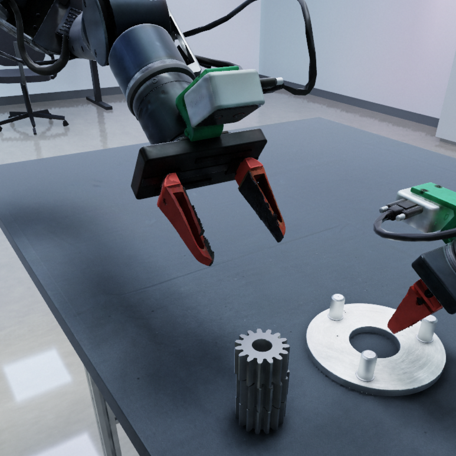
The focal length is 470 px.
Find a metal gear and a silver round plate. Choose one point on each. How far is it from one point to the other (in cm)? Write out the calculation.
Metal gear: pixel (277, 417), depth ≈ 38.3 cm
Silver round plate: pixel (388, 376), depth ≈ 43.7 cm
Difference in the image plane ≈ 10.8 cm
Depth difference = 43.7 - 38.3 = 5.4 cm
Straight-line distance = √(difference in the image plane² + depth difference²) = √(10.8² + 5.4²) = 12.1 cm
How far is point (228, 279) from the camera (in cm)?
58.7
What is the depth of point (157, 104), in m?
0.372
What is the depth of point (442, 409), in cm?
41.5
